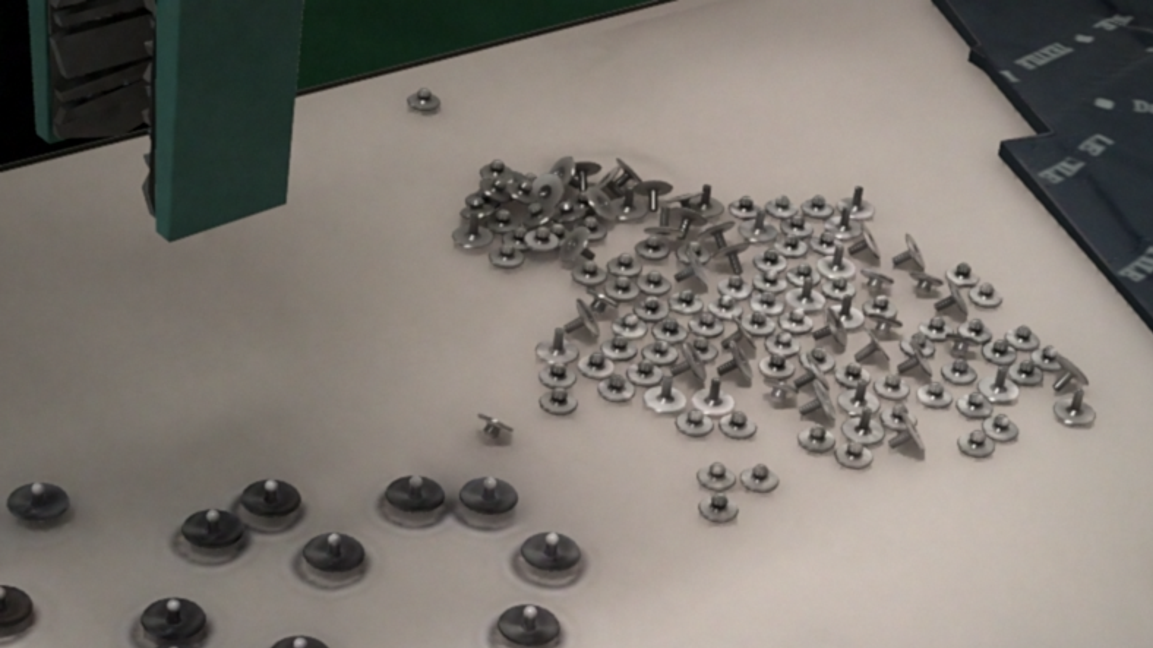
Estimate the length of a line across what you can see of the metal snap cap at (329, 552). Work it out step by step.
Actual span ≈ 1.2 cm
Edges: (303, 552), (365, 552)
Span in the image = 365 - 303 = 62 px
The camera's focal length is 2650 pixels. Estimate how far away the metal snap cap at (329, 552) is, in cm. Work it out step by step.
Depth = focal length · actual span / span in the image = 2650 · 1.2 / 62 = 51.3 cm
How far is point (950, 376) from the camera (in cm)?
60.0
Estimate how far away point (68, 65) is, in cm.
45.7
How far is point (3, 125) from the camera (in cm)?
102.8
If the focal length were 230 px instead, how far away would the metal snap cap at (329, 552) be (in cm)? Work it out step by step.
Depth = focal length · actual span / span in the image = 230 · 1.2 / 62 = 4.5 cm
